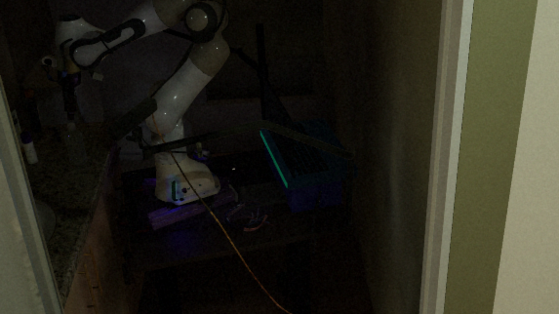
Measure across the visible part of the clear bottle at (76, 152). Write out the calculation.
Actual size ≈ 13.4 cm
Opposite edges: (72, 130), (79, 165)
Apparent size = sqrt((79 - 72)^2 + (165 - 130)^2) = 36 px
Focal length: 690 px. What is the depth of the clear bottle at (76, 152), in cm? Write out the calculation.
Distance from the camera = focal length * actual size / apparent size = 690 * 13.4 / 36 = 256.8 cm
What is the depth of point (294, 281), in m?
2.76
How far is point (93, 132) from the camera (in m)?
2.73
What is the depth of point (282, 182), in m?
2.49
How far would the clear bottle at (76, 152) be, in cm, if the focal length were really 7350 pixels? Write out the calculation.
Distance from the camera = focal length * actual size / apparent size = 7350 * 13.4 / 36 = 2735.8 cm
